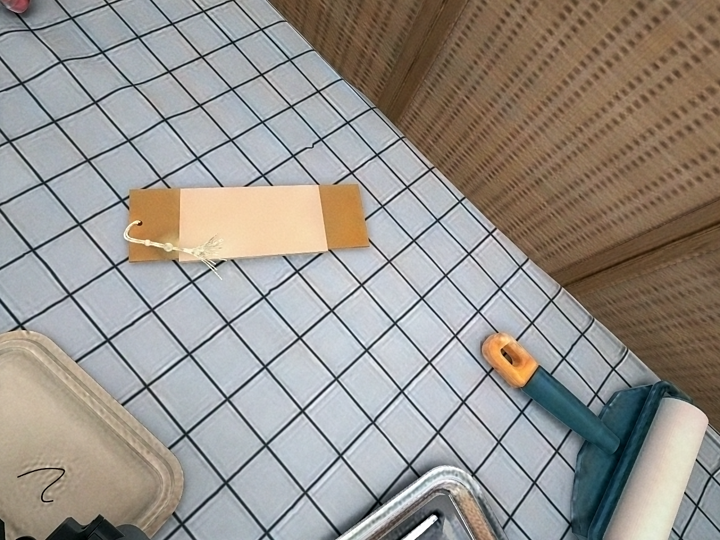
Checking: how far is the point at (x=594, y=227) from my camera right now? The depth is 702 millimeters.
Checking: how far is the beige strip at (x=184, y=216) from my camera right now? The depth is 369 millimeters.
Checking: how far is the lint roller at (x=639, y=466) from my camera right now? The depth is 382 millimeters.
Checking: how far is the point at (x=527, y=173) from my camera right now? The depth is 729 millimeters.
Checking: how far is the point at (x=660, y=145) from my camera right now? The depth is 556 millimeters.
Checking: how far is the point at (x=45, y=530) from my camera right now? The depth is 275 millimeters.
